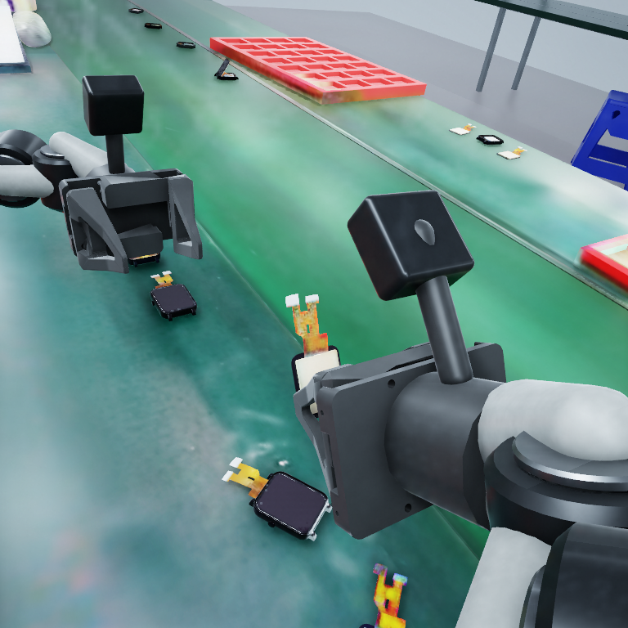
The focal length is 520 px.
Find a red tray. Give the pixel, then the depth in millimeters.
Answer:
(330,69), 1349 millimeters

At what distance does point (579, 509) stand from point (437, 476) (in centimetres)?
8.4

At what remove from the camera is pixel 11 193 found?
487 millimetres

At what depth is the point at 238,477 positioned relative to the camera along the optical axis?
0.377 meters

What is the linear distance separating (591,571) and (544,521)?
37mm

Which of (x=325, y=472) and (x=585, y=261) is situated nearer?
(x=325, y=472)

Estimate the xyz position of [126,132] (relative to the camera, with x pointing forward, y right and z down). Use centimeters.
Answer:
(42.3, -15.4, -14.8)

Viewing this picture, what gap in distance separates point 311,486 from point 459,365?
0.201 metres

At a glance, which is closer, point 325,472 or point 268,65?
point 325,472

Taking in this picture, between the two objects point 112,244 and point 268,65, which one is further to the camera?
point 268,65

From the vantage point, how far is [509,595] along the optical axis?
4.13 inches

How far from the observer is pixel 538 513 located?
119 mm

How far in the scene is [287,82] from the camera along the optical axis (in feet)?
4.078

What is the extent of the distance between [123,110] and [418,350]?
0.998 ft

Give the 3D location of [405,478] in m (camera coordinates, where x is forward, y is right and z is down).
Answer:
(0.215, 0.038, 0.069)

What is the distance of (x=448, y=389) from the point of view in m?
0.209

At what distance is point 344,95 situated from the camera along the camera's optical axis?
1192mm

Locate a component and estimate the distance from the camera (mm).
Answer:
(391,617), 314 mm

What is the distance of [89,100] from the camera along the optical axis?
1.268ft
